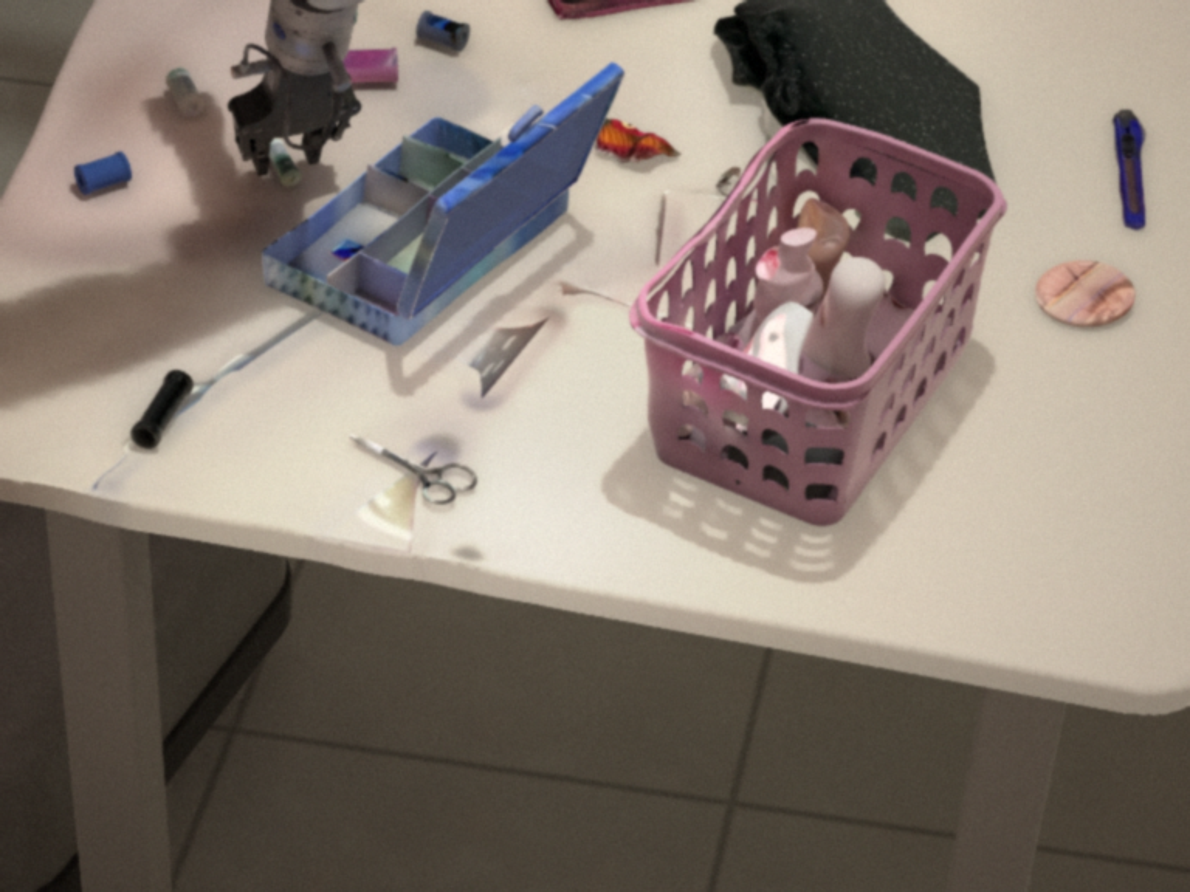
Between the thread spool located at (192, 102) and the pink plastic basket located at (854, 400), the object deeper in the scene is the thread spool.
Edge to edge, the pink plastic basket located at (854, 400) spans 0.19 m.
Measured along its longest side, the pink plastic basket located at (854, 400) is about 0.27 m.
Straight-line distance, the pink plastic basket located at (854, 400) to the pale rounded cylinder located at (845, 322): 0.15 m.
